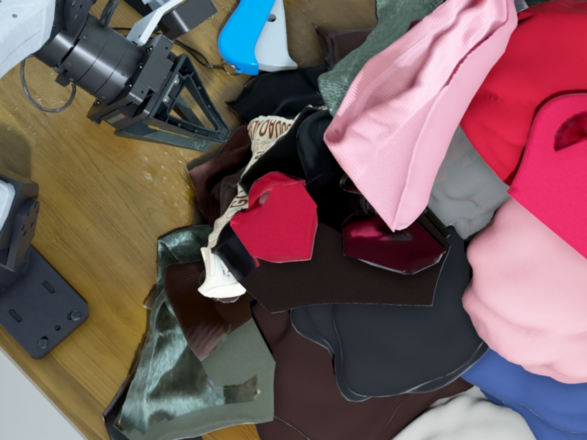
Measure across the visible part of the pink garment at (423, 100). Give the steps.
Actual size ≈ 9.4 cm
Edges: (360, 69), (460, 119)
Apparent size = sqrt((460 - 360)^2 + (119 - 69)^2) = 112 px
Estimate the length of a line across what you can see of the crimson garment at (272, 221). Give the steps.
Actual size ≈ 7.6 cm
Edges: (266, 260), (282, 172)
Apparent size = sqrt((282 - 266)^2 + (260 - 172)^2) = 89 px
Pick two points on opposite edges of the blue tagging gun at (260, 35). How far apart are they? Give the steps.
Actual size ≈ 6.7 cm
Edges: (217, 42), (286, 31)
Apparent size = sqrt((286 - 217)^2 + (42 - 31)^2) = 70 px
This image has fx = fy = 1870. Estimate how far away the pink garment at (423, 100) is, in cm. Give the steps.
Depth = focal length * actual size / apparent size = 1870 * 9.4 / 112 = 156.9 cm
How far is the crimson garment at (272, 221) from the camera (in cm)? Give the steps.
Depth = focal length * actual size / apparent size = 1870 * 7.6 / 89 = 159.7 cm
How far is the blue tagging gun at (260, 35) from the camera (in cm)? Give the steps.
Depth = focal length * actual size / apparent size = 1870 * 6.7 / 70 = 179.0 cm
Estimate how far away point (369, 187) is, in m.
1.54
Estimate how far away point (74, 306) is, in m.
1.71
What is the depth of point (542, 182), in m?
1.54
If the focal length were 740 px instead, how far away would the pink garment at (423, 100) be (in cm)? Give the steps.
Depth = focal length * actual size / apparent size = 740 * 9.4 / 112 = 62.1 cm
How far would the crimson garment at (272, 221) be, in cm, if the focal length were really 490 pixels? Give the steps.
Depth = focal length * actual size / apparent size = 490 * 7.6 / 89 = 41.8 cm
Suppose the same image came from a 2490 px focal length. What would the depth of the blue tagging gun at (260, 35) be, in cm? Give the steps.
Depth = focal length * actual size / apparent size = 2490 * 6.7 / 70 = 238.3 cm
